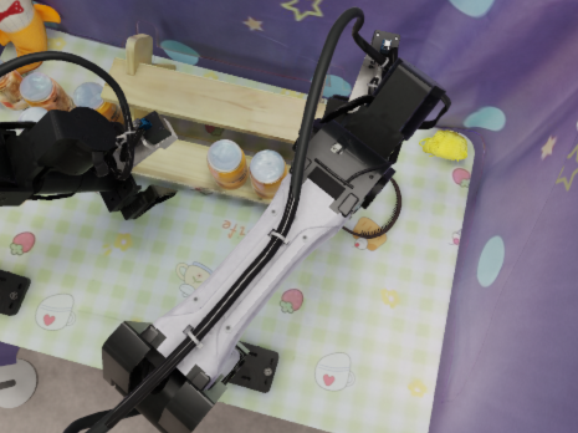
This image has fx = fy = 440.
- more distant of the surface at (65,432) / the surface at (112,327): the surface at (112,327)
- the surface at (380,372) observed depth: 76.7 centimeters
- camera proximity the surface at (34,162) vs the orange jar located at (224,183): the surface at (34,162)
